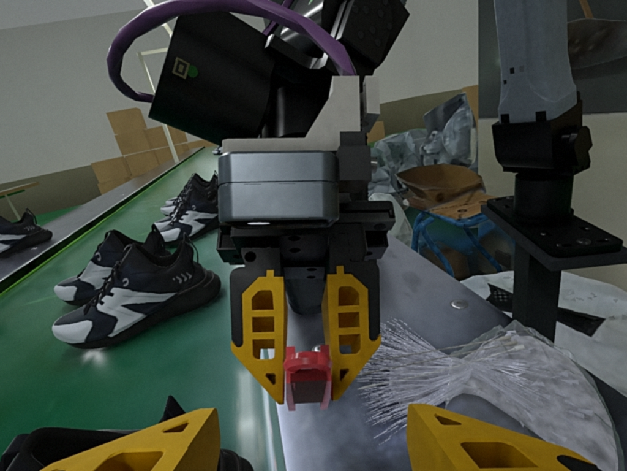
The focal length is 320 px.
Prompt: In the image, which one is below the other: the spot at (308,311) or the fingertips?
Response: the fingertips

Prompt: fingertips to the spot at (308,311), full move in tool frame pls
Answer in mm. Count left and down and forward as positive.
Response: +3, +110, +256

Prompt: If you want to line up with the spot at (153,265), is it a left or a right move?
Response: left

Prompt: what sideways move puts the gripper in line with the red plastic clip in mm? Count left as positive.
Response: +5

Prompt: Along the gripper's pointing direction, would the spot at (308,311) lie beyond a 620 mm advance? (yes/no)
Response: no

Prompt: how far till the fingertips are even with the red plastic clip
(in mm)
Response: 36

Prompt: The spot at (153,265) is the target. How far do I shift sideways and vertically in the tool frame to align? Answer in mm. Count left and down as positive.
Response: +219, +88

